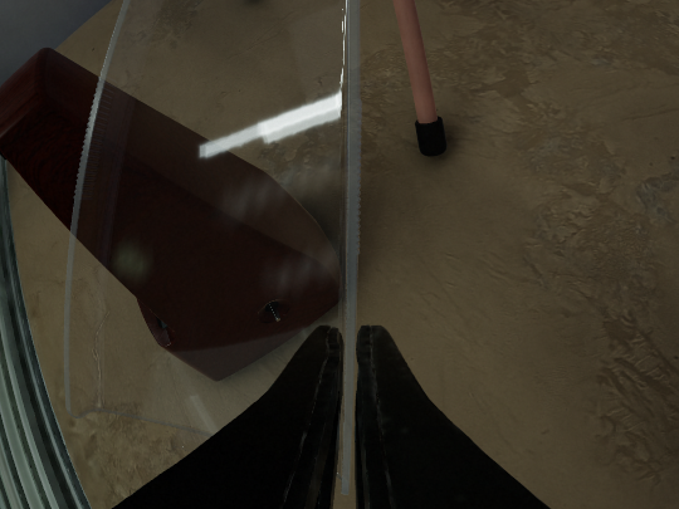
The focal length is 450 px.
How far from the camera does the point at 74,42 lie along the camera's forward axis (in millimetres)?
538

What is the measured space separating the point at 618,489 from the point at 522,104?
25.5 cm

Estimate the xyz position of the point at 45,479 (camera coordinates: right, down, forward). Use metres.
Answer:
(-0.241, 0.187, 0.281)

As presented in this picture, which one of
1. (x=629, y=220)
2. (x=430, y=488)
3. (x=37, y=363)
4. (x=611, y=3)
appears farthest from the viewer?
(x=37, y=363)

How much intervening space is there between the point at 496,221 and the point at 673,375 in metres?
0.143

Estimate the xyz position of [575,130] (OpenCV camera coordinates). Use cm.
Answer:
(16.0, -8.3, 26.6)

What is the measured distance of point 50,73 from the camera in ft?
0.383

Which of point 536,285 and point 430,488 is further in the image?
point 536,285

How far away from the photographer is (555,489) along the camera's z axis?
194 mm

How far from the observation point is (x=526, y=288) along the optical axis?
0.786 feet

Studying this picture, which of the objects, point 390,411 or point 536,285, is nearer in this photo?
point 390,411

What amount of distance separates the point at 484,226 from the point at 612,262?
82mm

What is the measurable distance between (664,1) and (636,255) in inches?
10.49

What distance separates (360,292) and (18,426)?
33.2 centimetres

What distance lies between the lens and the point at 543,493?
19.5 cm

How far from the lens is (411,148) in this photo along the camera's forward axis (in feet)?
0.972

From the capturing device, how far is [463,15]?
33.4 cm

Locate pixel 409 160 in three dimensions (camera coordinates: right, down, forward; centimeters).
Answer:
(4.7, -6.3, 29.3)

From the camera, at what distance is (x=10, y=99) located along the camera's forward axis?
11.1 cm

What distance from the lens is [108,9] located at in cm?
54.6

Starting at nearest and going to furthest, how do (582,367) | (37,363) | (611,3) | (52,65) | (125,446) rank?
(52,65) → (582,367) → (125,446) → (611,3) → (37,363)

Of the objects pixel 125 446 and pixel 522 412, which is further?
pixel 125 446

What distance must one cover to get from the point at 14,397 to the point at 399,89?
43.8 centimetres
